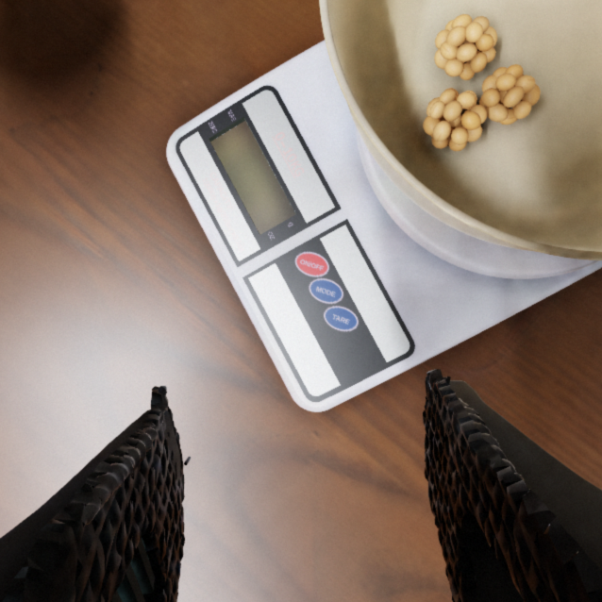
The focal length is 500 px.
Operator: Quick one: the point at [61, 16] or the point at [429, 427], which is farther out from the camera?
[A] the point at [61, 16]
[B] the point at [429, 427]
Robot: [A] the point at [61, 16]
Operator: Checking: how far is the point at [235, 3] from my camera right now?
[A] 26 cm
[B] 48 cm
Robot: [A] 26 cm
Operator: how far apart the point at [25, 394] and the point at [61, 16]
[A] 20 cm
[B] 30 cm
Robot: [A] 20 cm
